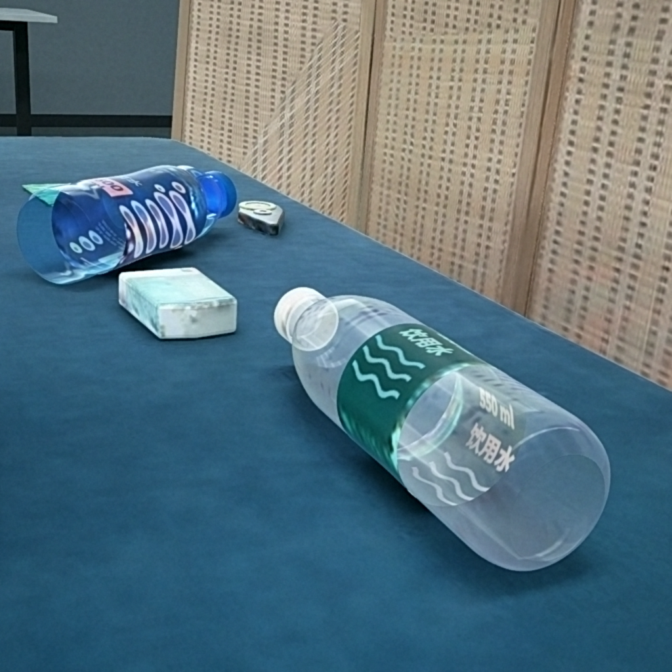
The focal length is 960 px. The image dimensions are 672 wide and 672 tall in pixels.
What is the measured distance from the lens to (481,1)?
1165 millimetres

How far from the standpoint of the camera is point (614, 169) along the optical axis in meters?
0.95

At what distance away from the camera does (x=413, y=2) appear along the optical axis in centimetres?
134.5

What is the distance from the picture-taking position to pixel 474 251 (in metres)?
1.21

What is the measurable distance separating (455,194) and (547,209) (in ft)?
0.72

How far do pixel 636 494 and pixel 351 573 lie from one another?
15.3 centimetres

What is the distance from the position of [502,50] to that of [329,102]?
494 mm

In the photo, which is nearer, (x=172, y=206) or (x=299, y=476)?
(x=299, y=476)

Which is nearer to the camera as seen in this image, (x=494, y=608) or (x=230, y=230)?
(x=494, y=608)

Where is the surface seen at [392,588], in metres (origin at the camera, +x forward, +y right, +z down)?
(0.356, 0.021, 0.094)

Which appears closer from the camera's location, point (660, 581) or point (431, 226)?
point (660, 581)

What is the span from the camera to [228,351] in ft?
1.89

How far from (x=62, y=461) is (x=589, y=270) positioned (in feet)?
2.29

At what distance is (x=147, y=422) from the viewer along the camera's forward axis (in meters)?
0.47

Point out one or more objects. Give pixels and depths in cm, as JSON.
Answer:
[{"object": "blue bottle", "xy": [88, 246], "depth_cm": 65.0}, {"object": "white bottle cap", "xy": [285, 313], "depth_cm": 52.9}]

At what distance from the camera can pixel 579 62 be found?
3.234ft

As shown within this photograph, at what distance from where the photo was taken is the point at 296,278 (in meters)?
0.73

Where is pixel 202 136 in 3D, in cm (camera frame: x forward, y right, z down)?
(178.3, -24.9, -37.1)
